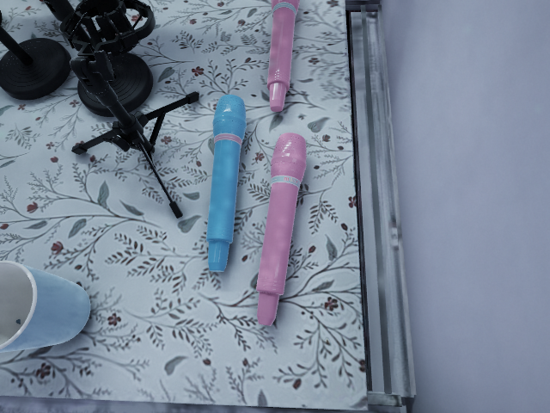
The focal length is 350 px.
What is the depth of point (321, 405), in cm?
37.2
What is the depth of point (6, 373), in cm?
40.2
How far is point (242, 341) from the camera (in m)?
0.399
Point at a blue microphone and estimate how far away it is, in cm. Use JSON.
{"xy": [227, 157], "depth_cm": 44.2}
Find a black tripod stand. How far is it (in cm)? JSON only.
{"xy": [99, 70], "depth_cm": 33.1}
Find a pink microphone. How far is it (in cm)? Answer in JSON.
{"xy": [278, 231], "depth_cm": 40.5}
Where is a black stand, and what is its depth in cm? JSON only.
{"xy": [32, 59], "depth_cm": 53.7}
